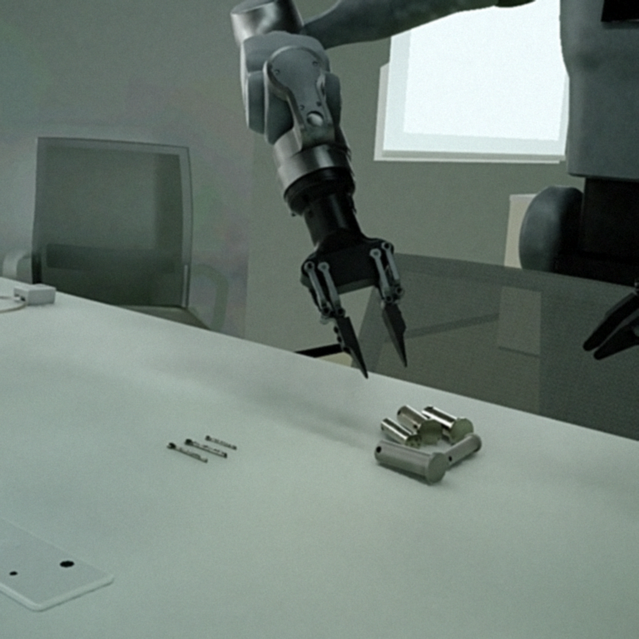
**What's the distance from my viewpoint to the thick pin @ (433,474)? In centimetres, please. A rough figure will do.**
82

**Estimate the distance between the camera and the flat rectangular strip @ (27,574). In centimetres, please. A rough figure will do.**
61

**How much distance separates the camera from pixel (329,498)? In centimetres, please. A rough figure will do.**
77

